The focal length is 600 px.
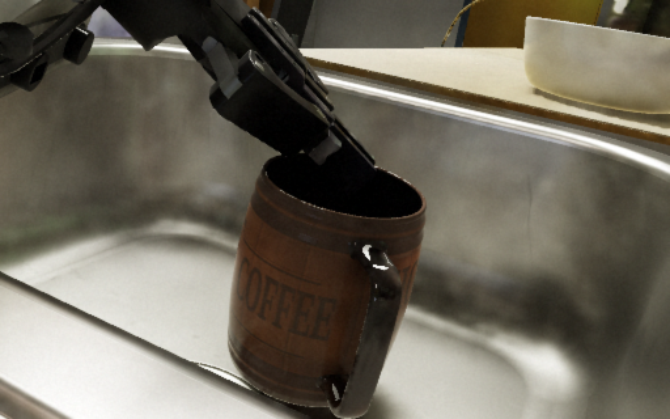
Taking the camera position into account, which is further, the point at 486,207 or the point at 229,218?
the point at 229,218

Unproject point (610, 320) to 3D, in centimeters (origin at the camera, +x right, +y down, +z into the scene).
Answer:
(17.0, 6.8, 37.1)

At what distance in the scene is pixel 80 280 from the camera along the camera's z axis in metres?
0.413

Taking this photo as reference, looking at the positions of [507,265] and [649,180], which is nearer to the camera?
[649,180]

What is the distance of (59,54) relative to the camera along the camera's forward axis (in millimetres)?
328

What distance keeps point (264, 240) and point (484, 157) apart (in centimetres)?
20.4

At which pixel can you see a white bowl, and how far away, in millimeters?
(580, 63), 527 millimeters

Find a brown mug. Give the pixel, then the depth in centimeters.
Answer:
(308, 346), 28.5 centimeters

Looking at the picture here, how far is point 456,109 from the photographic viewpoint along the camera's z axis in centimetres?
42.7

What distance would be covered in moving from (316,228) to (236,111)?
0.062m

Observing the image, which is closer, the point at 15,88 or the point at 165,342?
the point at 15,88

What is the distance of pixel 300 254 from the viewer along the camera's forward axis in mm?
272

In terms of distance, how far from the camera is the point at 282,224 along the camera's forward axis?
0.274 meters

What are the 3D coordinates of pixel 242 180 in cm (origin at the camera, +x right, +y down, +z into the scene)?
(-8.0, -2.5, 52.0)

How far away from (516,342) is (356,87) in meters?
0.218

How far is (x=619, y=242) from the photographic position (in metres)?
0.372

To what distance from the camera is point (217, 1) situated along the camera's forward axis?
0.284m

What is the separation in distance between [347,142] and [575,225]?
0.177 metres

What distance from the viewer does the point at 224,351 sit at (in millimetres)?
366
